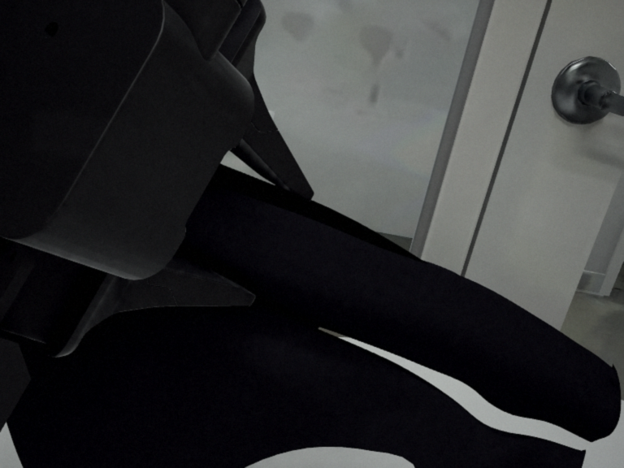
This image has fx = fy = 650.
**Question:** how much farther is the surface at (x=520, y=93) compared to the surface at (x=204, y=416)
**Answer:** 57.0 centimetres.

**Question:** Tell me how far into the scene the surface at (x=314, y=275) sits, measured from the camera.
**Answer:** 22.6 centimetres.

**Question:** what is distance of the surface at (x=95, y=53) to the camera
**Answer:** 10.8 centimetres.

